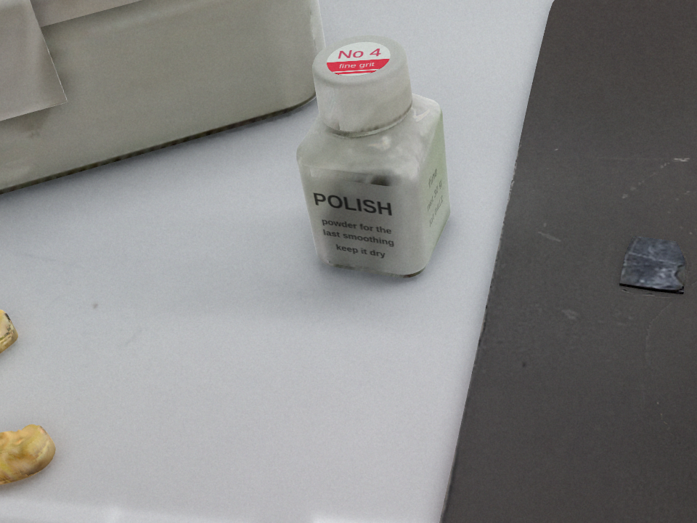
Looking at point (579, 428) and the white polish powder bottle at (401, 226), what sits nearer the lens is point (579, 428).
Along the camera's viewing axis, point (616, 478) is 254 millimetres out.
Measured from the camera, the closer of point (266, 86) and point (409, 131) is point (409, 131).
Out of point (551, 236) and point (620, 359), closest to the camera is point (620, 359).
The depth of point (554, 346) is 291 millimetres.
